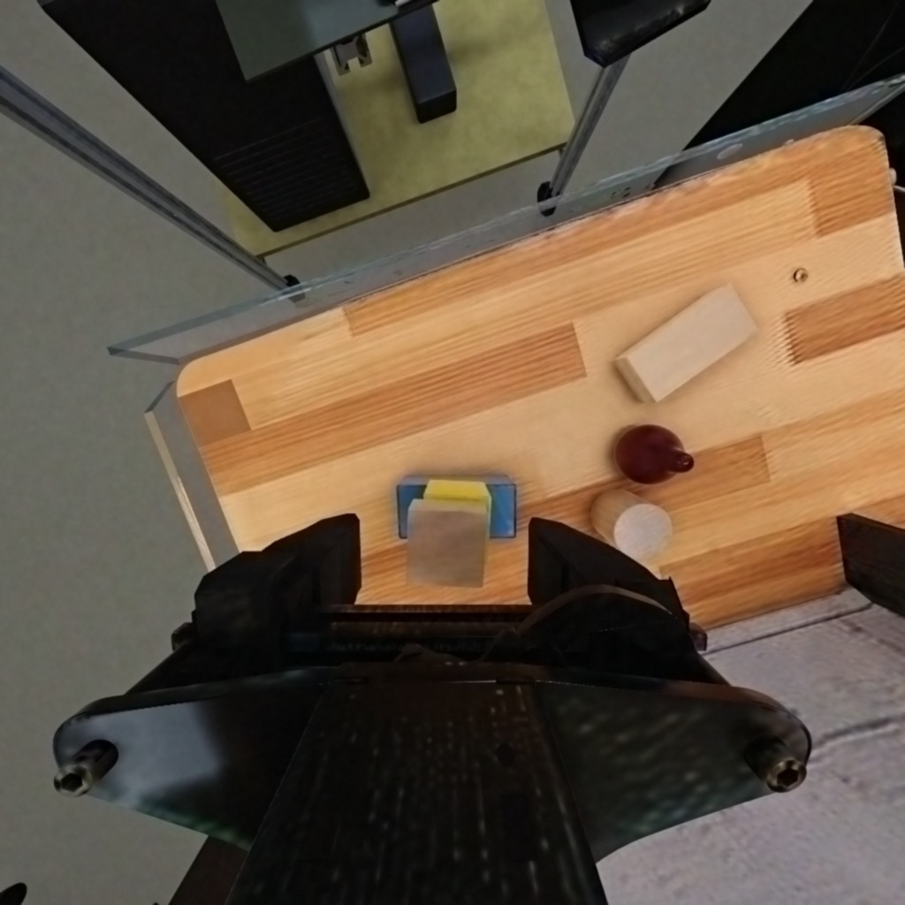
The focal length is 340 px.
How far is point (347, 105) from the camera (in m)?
0.501
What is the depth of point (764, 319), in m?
0.183
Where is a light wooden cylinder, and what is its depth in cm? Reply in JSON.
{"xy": [635, 539], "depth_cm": 16.9}
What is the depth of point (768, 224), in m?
0.177
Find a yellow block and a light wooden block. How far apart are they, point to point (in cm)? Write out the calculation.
Yellow block: at (450, 491), depth ≈ 14.5 cm
Light wooden block: at (457, 527), depth ≈ 12.5 cm
Offset in the image plane ≈ 1.1 cm
Depth offset = 14.5 − 12.5 = 2.0 cm
Straight-line distance = √(offset in the image plane² + depth offset²) = √(1.1² + 2.0²) = 2.3 cm
